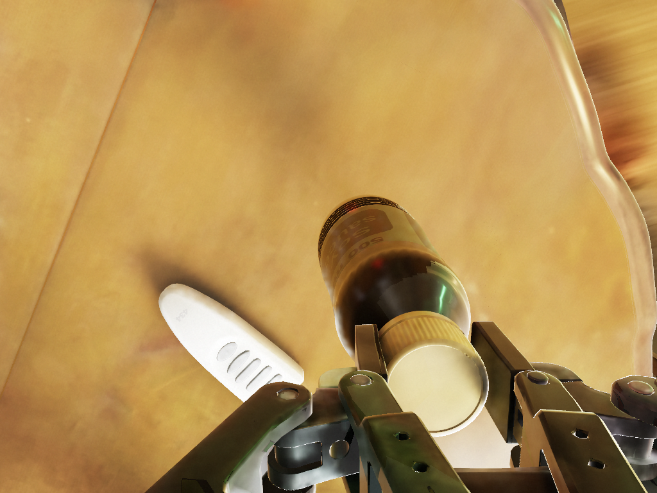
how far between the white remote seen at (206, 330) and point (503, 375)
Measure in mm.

about 283 millimetres

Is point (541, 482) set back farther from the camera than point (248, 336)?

no

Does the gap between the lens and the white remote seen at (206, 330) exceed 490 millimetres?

no

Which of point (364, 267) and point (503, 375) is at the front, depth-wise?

point (503, 375)

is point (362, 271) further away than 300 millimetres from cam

no

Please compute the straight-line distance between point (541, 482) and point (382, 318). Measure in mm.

about 89 millimetres

